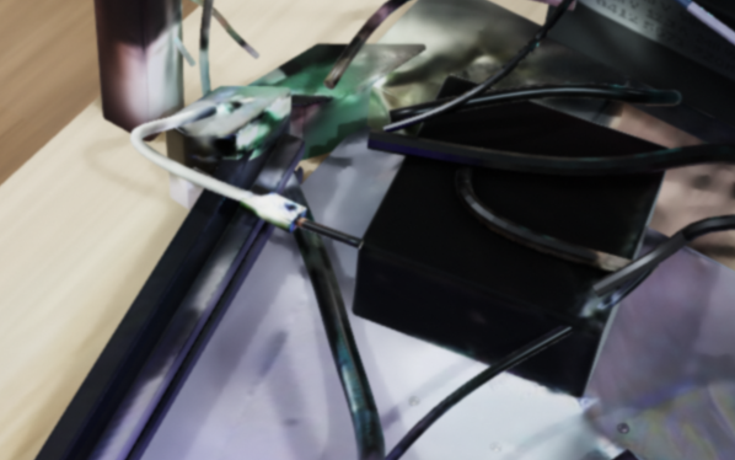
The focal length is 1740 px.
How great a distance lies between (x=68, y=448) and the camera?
680mm

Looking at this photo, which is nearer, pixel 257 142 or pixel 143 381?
pixel 143 381

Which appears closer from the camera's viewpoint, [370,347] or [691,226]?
[691,226]

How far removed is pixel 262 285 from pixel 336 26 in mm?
182

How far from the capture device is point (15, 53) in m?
1.955

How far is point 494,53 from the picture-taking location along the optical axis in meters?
0.835

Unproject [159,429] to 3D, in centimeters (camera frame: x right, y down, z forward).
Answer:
(-8.6, 8.3, 72.0)

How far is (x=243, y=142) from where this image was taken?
77.6cm

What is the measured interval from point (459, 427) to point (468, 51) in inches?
7.82

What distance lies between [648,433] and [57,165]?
0.303 meters

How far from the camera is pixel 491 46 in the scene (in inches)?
33.01

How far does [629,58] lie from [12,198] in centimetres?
29.7

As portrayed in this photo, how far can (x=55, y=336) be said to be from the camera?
0.760 m

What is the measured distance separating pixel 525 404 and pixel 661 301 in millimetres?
88

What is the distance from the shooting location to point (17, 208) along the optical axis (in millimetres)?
804

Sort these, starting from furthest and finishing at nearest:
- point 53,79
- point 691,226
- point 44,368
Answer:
1. point 53,79
2. point 44,368
3. point 691,226

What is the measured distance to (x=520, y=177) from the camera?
0.755 metres

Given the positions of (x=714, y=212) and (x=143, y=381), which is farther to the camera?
(x=714, y=212)

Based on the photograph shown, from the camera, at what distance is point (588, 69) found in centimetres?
83.2

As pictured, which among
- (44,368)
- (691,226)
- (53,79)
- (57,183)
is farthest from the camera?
(53,79)

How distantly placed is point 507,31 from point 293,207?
175 millimetres

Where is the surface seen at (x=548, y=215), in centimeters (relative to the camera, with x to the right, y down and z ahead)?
(7.8, -0.6, 74.2)

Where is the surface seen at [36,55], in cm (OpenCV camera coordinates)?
(-37.3, -19.6, 195.5)
